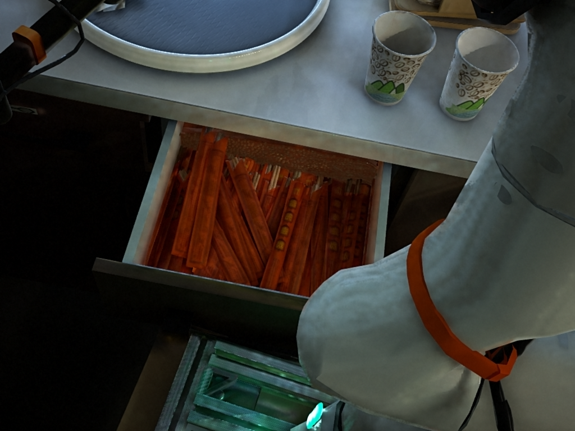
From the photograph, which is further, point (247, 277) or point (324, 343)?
point (247, 277)

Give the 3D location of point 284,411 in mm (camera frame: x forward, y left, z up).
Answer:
(835, 3, -256)

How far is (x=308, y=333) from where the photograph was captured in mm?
468

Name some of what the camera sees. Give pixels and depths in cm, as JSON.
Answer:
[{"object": "paper cup", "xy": [405, 49], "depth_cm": 94.2}, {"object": "pack", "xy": [307, 225], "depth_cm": 98.7}]

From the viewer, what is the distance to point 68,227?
1.282 meters

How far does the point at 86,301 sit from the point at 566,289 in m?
1.473

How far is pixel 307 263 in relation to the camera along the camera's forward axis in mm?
963

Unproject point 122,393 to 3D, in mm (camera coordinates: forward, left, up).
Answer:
(1542, 397, -427)

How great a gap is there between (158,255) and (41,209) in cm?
42.8

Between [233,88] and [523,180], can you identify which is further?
[233,88]

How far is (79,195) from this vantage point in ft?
3.849

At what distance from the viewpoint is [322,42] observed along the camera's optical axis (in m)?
1.014

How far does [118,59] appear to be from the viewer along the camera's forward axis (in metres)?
0.943

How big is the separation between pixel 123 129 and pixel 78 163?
5.73 inches

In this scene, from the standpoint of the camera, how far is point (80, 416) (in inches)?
59.14

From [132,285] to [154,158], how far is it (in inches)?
12.18

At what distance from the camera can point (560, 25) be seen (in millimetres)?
315

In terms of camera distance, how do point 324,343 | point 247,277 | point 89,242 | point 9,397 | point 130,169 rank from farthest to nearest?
1. point 9,397
2. point 89,242
3. point 130,169
4. point 247,277
5. point 324,343
